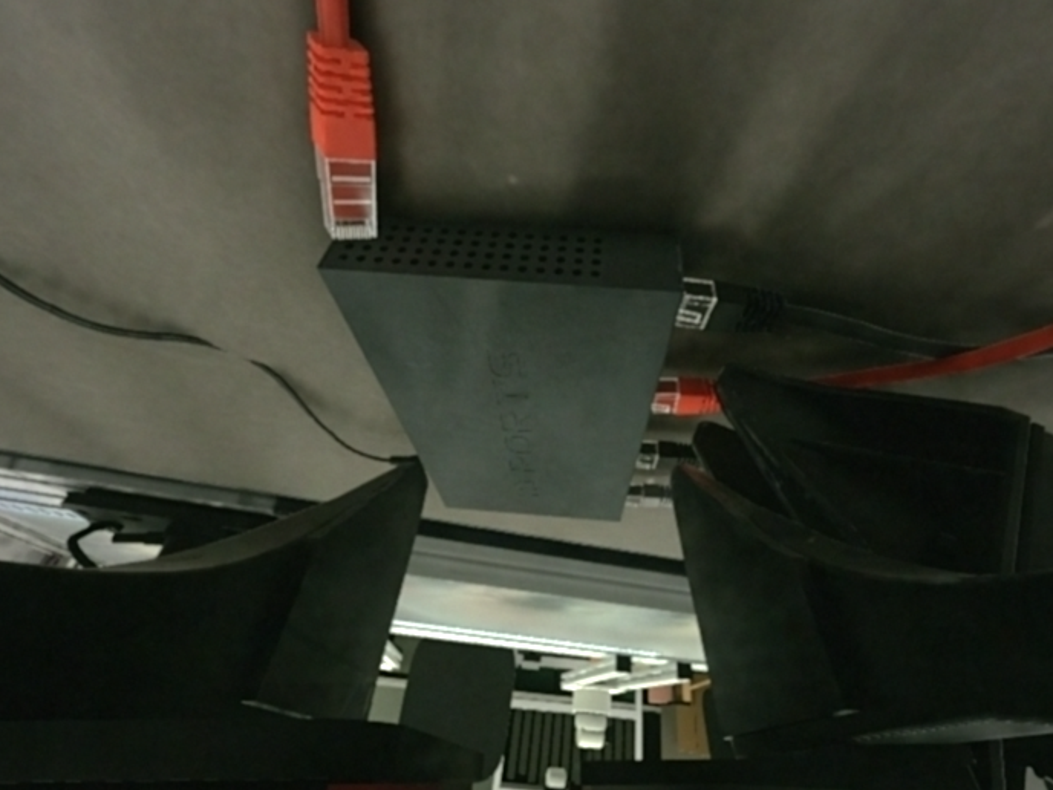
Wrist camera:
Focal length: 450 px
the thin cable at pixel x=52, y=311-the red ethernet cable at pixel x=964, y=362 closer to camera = red ethernet cable
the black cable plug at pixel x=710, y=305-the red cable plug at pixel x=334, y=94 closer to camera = red cable plug
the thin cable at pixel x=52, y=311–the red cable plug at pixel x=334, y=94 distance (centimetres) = 16.0
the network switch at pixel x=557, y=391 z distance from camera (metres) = 0.157
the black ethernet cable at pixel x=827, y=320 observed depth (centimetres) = 13.5
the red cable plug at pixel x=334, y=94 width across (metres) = 0.015
